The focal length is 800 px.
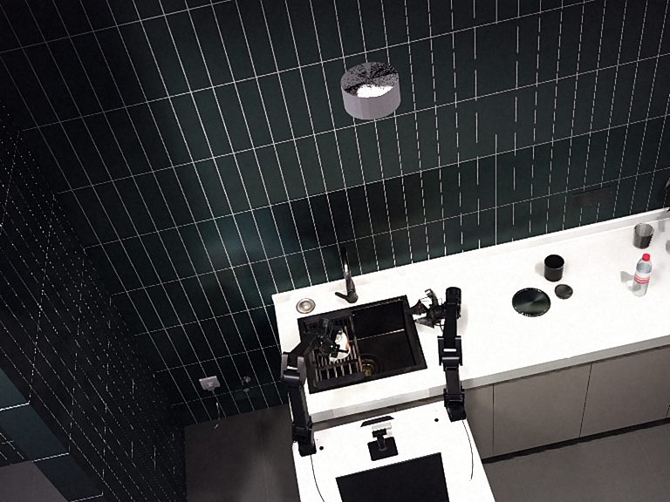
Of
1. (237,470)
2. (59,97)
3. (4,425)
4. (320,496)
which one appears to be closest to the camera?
(4,425)

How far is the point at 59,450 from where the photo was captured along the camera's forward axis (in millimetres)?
2519

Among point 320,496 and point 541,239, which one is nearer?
point 320,496

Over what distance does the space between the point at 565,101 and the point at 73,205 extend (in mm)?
1918

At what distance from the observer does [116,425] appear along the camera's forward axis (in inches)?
121.32

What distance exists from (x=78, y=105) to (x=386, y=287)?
5.115ft

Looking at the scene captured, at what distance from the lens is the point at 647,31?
2.88 metres

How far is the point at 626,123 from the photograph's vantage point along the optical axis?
3.18 meters

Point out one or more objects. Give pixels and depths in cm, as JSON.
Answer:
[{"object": "cupboard door", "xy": [523, 414], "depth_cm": 350.4}, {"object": "water bottle", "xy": [640, 271], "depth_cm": 323.6}, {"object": "drain basket", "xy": [359, 375], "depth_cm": 328.0}, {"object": "glass", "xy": [642, 235], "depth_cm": 355.3}, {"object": "black beaker", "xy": [551, 273], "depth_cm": 342.5}]

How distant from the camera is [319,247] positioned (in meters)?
3.40

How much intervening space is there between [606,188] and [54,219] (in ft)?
7.40

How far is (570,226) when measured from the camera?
11.715ft

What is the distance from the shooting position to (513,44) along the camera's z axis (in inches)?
111.14

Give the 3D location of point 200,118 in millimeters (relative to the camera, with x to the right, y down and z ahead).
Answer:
(-479, -473, 2829)

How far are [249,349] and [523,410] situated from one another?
1.31m

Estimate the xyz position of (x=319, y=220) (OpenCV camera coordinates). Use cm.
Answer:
(-6.3, -12.5, 329.2)

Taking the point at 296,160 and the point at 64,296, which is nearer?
the point at 64,296

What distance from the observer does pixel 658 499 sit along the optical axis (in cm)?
360.0
